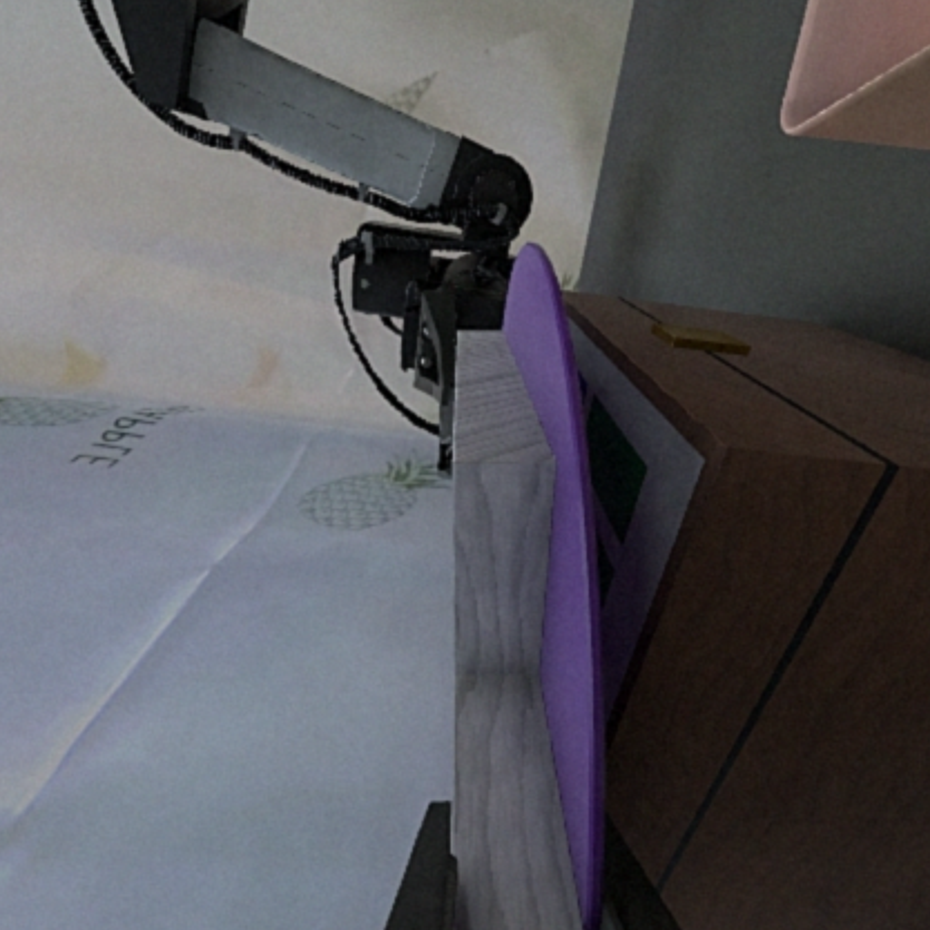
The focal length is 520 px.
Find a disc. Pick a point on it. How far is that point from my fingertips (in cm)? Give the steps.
Where the fingertips would meet: pixel (511, 821), depth ≈ 8.9 cm
Disc: pixel (572, 580), depth ≈ 7.3 cm
Forward = object depth − fingertip depth = 7.3 − 8.9 = -1.6 cm
Right of the fingertips ≈ 0.7 cm
Down from the fingertips ≈ -4.5 cm
Distance = √(forward² + right² + down²) = √((-1.6)² + 0.7² + (-4.5)²) = 4.8 cm
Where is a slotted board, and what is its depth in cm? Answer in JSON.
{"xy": [511, 772], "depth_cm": 8.5}
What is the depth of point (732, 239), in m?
0.28
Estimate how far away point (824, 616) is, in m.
0.09
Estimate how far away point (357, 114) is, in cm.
36.2
